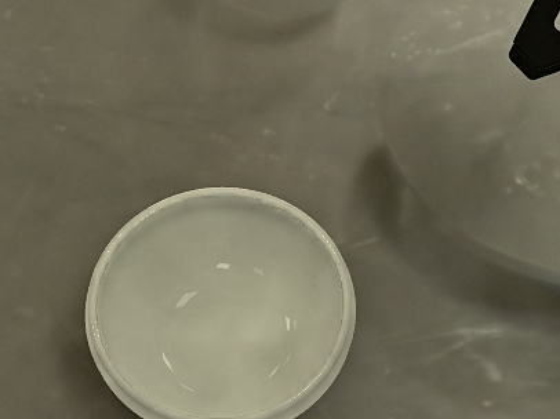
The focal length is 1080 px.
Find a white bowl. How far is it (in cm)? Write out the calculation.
Pixel: (273, 313)
Opposite edges: (85, 313), (355, 313)
Apparent size = 355 - 85 = 270 px
Actual size ≈ 12.1 cm
Distance = focal length * actual size / apparent size = 1080 * 12.1 / 270 = 48.4 cm
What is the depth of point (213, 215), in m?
0.536
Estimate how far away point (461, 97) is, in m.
0.613
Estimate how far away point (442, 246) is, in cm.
55.7
